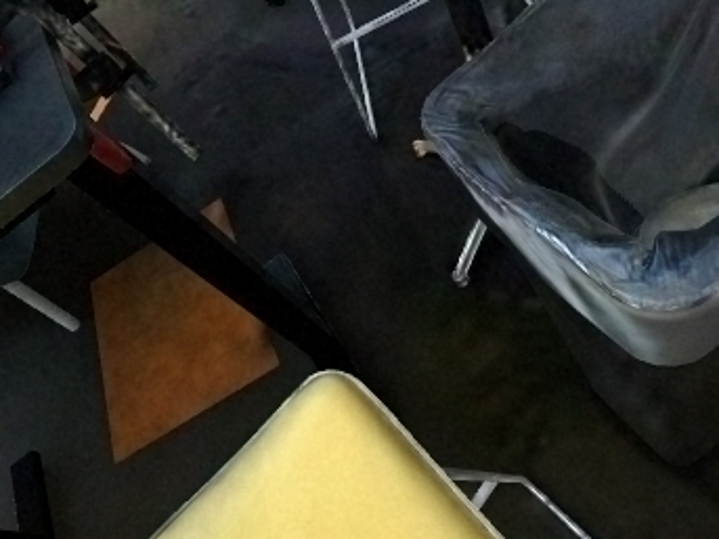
(1) Work out which of the spot at (606, 250) and the spot at (195, 179) is closer to the camera.
Options: the spot at (606, 250) | the spot at (195, 179)
Solution: the spot at (606, 250)
(2) I'd like to know which is nearer the camera: the spot at (250, 189) or the spot at (47, 164).
Options: the spot at (250, 189) | the spot at (47, 164)
Solution: the spot at (47, 164)
(3) Estimate the real-world distance between the spot at (47, 164) and the spot at (195, 179).
Options: 1.41 m | 0.66 m
Solution: 1.41 m
(4) Give the depth of the spot at (300, 261) relative to the camera.
Options: 0.17 m | 0.35 m | 0.72 m | 1.49 m
Solution: 1.49 m
(5) Tell me the distance from the viewpoint to the spot at (437, 496).
Options: 0.60 m | 0.32 m | 1.12 m | 2.10 m
Solution: 0.32 m
(6) So how far away from us is the spot at (340, 254) in this picture?
Options: 2.97 m | 0.70 m | 6.13 m | 1.44 m
Solution: 1.44 m
